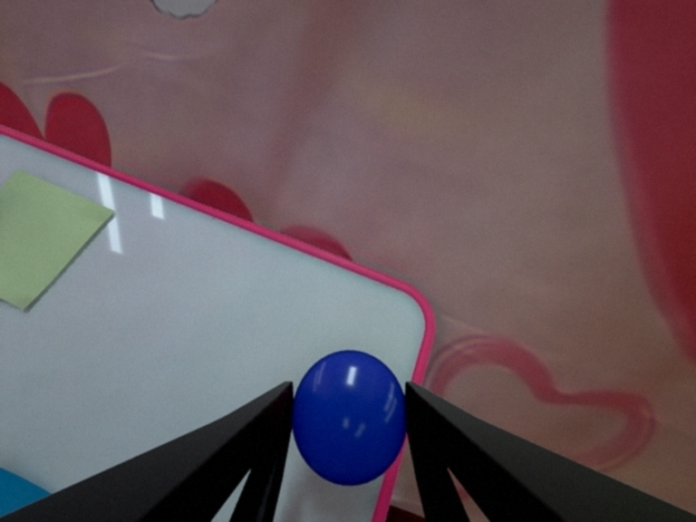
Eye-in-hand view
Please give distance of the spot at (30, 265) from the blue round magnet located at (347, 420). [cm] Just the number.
22.3
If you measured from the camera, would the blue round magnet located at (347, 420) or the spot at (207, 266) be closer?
blue round magnet located at (347, 420)
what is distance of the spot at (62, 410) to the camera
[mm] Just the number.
128
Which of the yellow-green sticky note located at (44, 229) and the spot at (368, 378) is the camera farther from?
yellow-green sticky note located at (44, 229)
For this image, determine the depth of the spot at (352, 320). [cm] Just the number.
14.6
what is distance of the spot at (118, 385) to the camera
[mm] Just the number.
132
